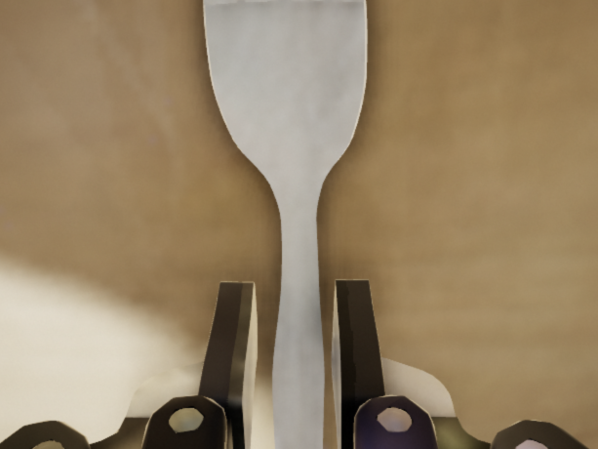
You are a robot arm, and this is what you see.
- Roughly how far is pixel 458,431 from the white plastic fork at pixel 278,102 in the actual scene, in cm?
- 6.5 centimeters.
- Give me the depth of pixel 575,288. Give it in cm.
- 15.1 centimeters.
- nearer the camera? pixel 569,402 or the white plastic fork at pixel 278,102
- The white plastic fork at pixel 278,102.
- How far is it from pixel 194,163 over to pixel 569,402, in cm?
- 12.2 centimeters.
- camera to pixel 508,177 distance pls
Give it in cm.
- 13.6 centimeters.
